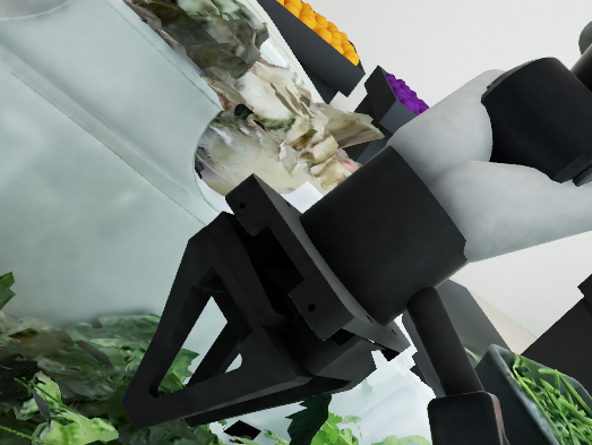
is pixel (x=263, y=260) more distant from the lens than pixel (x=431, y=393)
no
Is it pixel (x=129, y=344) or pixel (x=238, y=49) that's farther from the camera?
Ranking pixel (x=129, y=344) and pixel (x=238, y=49) by depth, the farther comes out as pixel (x=238, y=49).
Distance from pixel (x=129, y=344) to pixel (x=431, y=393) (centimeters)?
The straight-line distance between pixel (x=431, y=393) and pixel (x=129, y=344) is 29.0 cm.
